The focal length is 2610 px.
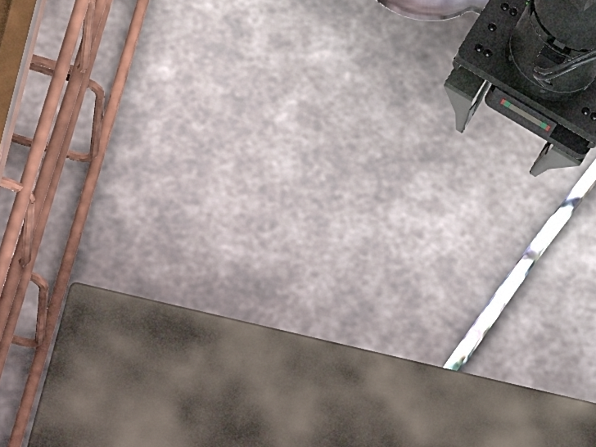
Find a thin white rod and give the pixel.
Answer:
(547, 237)

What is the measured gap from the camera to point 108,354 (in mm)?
1482

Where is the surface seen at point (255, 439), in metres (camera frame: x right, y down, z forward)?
(-0.024, 0.121, 1.470)

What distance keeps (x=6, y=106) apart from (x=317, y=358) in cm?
32.5

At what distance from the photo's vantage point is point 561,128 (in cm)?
158.8

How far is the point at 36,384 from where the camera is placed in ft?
5.480

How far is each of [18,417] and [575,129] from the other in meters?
0.399

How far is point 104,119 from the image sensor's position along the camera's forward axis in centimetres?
176.0

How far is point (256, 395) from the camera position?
4.861ft

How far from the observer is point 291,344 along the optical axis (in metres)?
1.498

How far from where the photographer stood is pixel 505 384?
150.4 cm

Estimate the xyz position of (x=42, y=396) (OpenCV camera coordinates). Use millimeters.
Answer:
(-143, 97, 1466)

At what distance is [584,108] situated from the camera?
5.158ft
